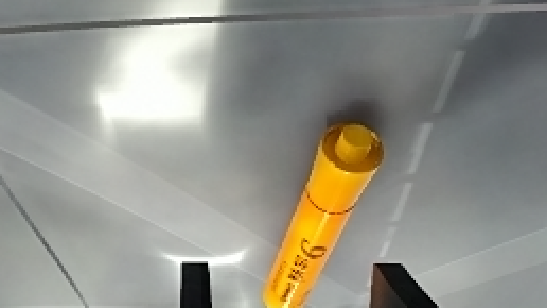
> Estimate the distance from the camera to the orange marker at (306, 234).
Roughly 212 mm
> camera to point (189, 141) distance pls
Roughly 193 mm
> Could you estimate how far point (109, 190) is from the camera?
Roughly 214 mm
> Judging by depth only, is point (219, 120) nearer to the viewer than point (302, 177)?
Yes
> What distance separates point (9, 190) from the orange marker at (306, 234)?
Roughly 108 mm
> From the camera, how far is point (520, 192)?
Roughly 222 mm
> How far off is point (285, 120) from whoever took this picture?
Roughly 187 mm
